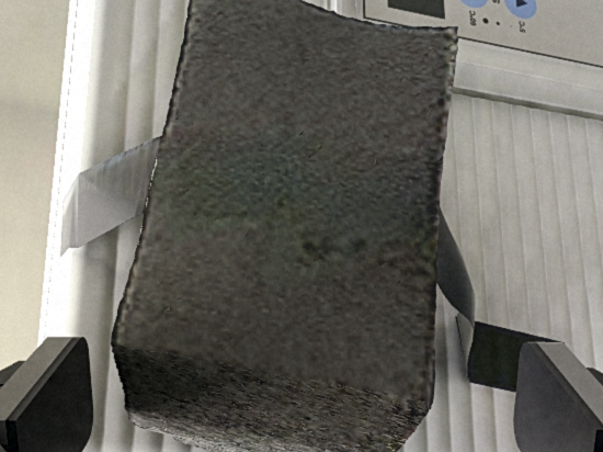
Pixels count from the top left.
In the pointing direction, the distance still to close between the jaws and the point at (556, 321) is 9 cm.
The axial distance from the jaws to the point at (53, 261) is 8 cm.
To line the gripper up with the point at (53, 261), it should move 8 cm to the left and 0 cm up.
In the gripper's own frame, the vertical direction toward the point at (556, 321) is down.
